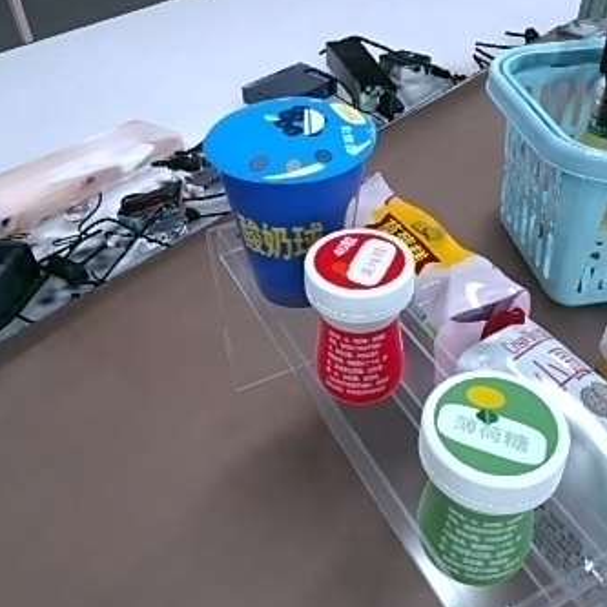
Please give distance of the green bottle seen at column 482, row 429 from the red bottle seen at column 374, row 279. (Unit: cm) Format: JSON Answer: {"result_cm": 9.5}
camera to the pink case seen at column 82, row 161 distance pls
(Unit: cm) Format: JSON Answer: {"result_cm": 87.1}
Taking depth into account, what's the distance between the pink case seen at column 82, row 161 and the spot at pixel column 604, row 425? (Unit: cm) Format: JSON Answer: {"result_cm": 74.6}
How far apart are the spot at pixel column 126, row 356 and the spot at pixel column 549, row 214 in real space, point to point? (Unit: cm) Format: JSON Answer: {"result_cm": 41.2}
